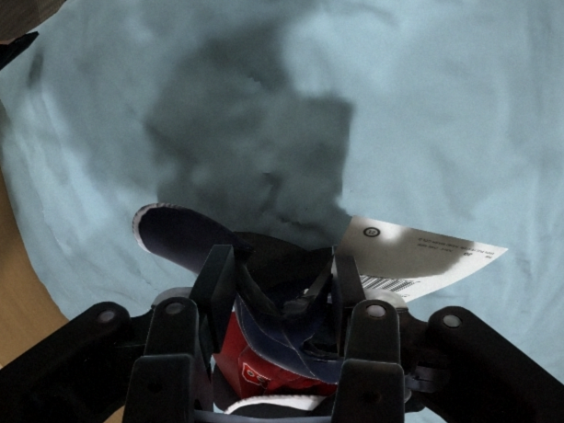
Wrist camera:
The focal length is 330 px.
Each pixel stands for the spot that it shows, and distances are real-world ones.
Based on this photo, what's the distance between pixel <370, 259> and pixel <109, 166>?
around 310 mm

Could you tell me how far apart pixel <479, 16> and pixel <328, 250> really are?
around 267 mm

Is pixel <370, 259> more than 60 mm from where the picture was taken? Reply YES or NO.
YES

